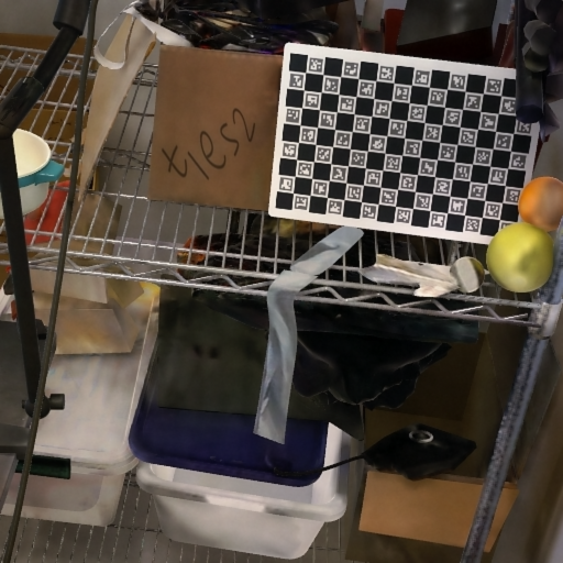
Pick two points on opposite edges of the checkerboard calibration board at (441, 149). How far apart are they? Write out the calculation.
True span ≈ 29.5 cm
Opposite edges: (276, 130), (534, 160)
Span in pixels = √((534 − 276)² + (160 − 130)²) = 260 px
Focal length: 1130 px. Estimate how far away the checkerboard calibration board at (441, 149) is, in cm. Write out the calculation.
Depth = focal length × true span ÷ span in pixels = 1130 × 29.5 ÷ 260 = 128.2 cm
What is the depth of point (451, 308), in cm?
159.2
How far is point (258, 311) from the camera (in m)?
1.461
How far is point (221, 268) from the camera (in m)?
1.287
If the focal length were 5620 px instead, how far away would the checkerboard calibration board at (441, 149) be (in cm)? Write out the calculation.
Depth = focal length × true span ÷ span in pixels = 5620 × 29.5 ÷ 260 = 637.7 cm
